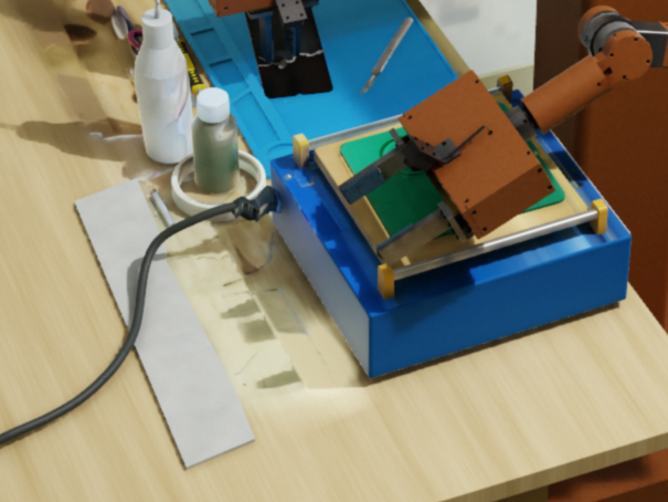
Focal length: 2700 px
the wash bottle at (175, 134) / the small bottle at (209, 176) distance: 0.2 ft
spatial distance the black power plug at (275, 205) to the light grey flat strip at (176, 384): 0.7 ft
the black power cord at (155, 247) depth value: 9.1 ft
